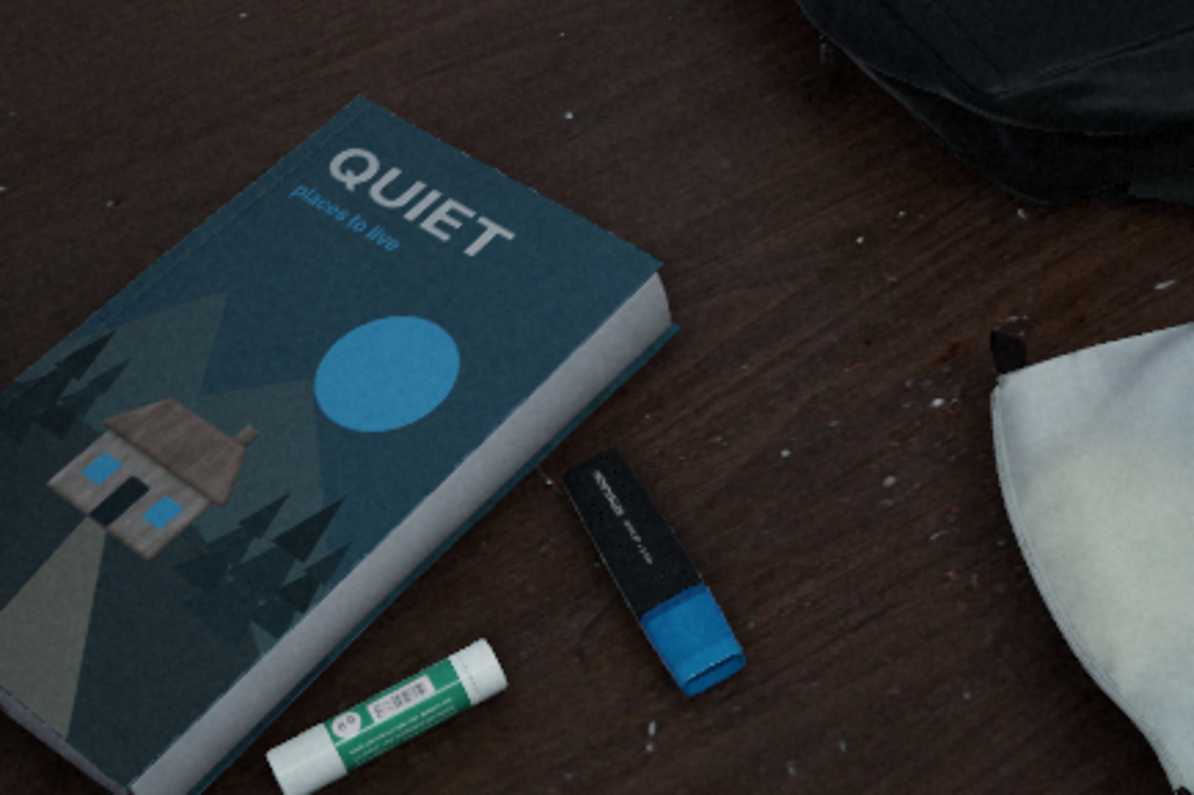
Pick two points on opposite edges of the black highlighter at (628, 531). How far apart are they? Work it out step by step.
Actual size ~ 2.6 cm
Edge pixels: (598, 550), (659, 514)
Size in the image = sqrt((659 - 598)**2 + (550 - 514)**2) = 71 px
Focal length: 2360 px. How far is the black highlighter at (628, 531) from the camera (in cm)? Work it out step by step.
Depth = focal length * actual size / size in the image = 2360 * 2.6 / 71 = 86.4 cm
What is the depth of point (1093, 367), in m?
0.844
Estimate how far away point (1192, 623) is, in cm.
76.5
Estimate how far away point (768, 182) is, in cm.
99.1
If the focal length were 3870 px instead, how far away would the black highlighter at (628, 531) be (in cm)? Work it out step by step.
Depth = focal length * actual size / size in the image = 3870 * 2.6 / 71 = 141.7 cm
